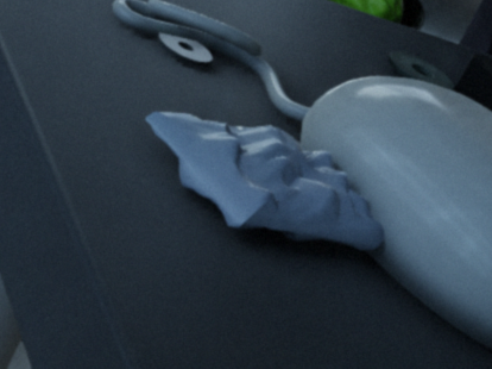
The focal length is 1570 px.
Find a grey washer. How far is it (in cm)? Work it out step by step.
Pixel: (191, 54)
Edges: (158, 40), (212, 58)
Size in the image = √((212 - 158)² + (58 - 40)²) = 57 px
Actual size ≈ 1.4 cm
Depth = focal length · actual size / size in the image = 1570 · 1.4 / 57 = 38.6 cm
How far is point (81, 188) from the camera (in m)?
0.289
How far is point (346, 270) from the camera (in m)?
0.312
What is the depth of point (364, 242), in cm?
31.6
